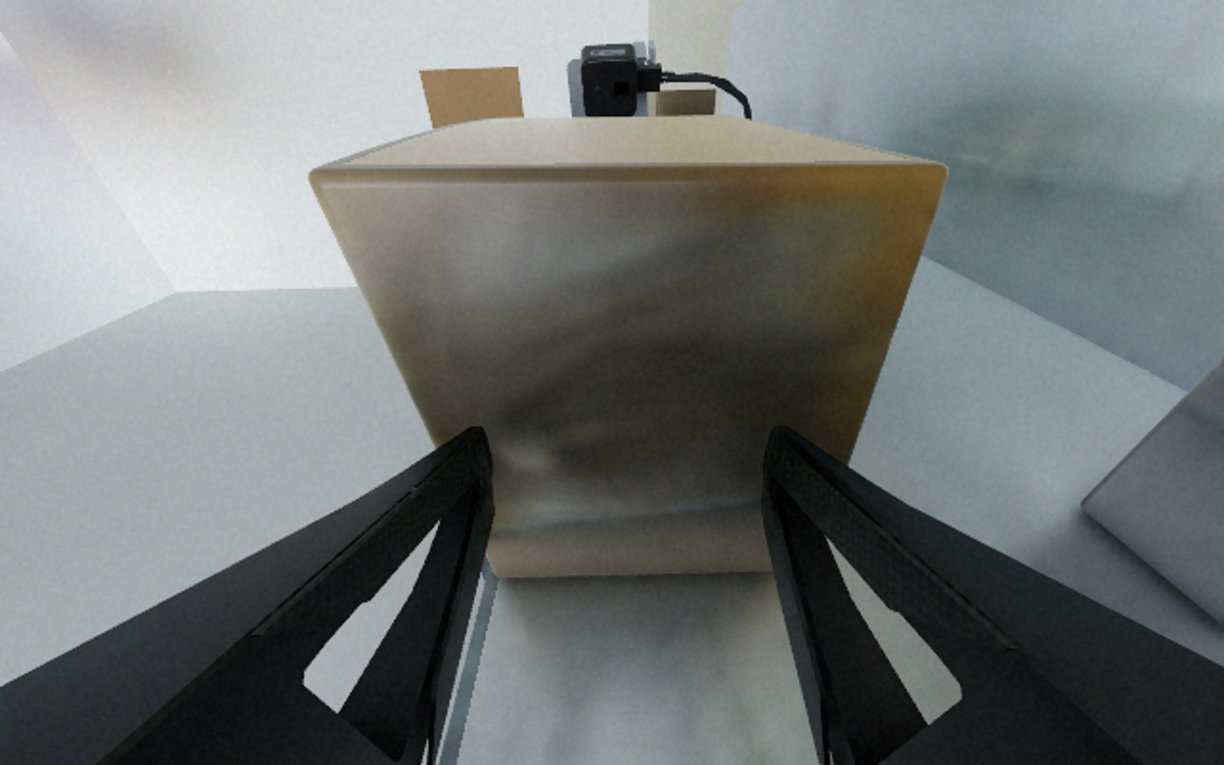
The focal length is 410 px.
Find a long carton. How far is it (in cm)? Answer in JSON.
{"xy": [567, 259], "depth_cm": 8.4}
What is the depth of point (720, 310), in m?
0.09
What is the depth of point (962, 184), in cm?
39.8
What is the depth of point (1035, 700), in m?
0.04
